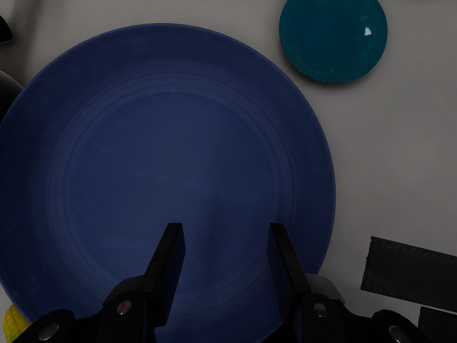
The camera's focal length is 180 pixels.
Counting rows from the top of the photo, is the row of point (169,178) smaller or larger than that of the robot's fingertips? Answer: smaller
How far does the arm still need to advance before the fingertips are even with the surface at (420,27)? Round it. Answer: about 5 inches
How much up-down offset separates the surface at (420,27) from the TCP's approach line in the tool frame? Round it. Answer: up: 5 inches
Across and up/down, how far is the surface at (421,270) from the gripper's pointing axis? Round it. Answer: right: 7 inches; down: 3 inches
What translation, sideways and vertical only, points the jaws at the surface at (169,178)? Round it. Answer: left: 2 inches; up: 0 inches
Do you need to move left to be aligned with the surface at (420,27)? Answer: no
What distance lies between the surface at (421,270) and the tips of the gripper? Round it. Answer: about 8 inches
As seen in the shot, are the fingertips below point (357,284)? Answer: no
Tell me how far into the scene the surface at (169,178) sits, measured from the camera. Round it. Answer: about 6 inches
